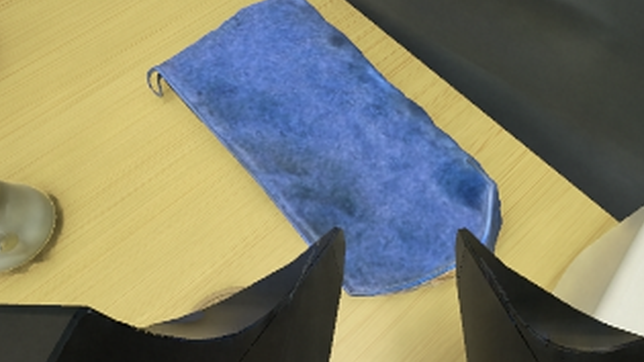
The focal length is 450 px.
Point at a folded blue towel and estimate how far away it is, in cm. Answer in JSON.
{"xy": [393, 164], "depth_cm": 43.2}
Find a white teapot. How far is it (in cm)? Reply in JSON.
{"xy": [11, 219], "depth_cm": 39.1}
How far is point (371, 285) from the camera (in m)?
0.407
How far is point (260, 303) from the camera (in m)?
0.084
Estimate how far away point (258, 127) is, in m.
0.464
